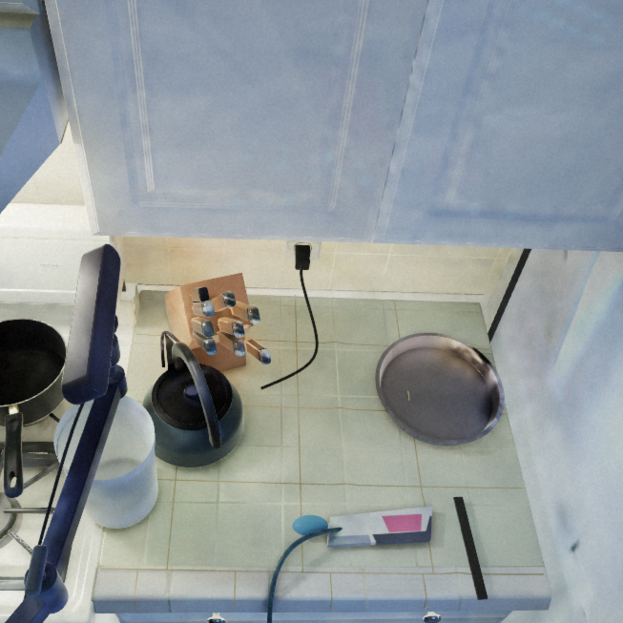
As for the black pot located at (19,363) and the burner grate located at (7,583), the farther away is the black pot.
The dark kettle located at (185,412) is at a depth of 117.1 cm.
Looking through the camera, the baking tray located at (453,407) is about 135.5 cm away.
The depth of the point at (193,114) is 78.0 cm.
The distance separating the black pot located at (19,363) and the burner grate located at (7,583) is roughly 39.5 cm.
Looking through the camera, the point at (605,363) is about 106.6 cm away.
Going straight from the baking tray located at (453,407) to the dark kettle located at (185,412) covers 51.4 cm.
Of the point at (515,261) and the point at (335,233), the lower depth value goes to the point at (335,233).
